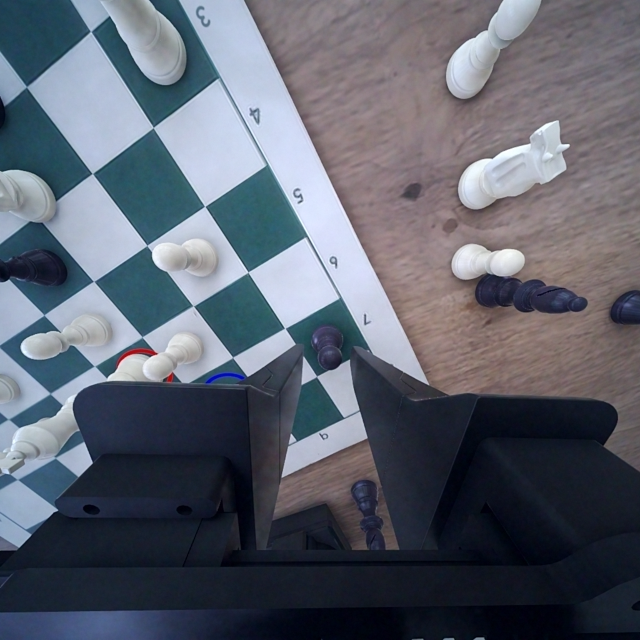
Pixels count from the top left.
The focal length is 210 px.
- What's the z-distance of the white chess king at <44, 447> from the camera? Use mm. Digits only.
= 82
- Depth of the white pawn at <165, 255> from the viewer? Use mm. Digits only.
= 87
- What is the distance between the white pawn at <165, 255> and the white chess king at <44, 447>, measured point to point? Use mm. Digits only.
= 87
